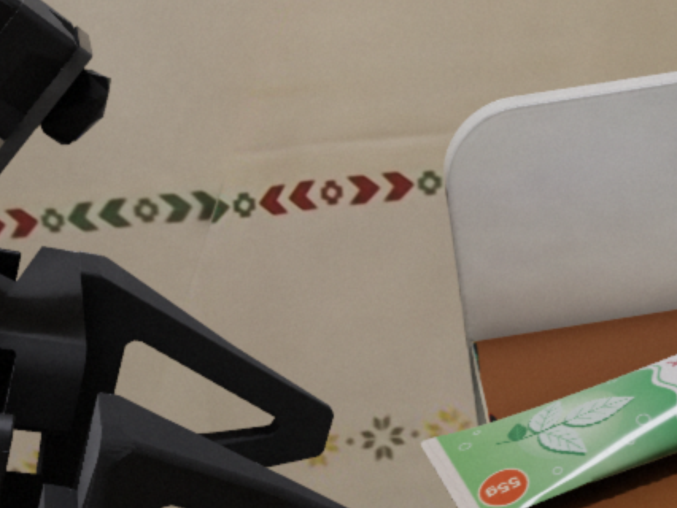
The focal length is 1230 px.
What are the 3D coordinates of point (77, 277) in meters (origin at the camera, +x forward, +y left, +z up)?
(0.313, 0.065, -0.006)

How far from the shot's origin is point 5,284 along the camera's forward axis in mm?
304

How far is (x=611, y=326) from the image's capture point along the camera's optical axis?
1.329ft

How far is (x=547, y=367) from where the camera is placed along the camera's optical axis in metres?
0.387

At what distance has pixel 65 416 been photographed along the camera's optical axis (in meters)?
0.273

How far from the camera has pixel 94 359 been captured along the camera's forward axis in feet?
1.065

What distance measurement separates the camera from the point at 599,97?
380mm

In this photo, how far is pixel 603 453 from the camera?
0.318 meters

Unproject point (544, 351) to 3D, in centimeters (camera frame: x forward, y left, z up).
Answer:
(39.7, -6.7, -3.2)

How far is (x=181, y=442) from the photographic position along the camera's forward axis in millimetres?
254

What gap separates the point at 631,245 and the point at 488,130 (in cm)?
6.3

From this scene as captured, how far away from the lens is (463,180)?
1.280 feet

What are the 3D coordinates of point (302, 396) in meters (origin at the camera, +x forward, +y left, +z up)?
(0.338, 0.010, -0.039)
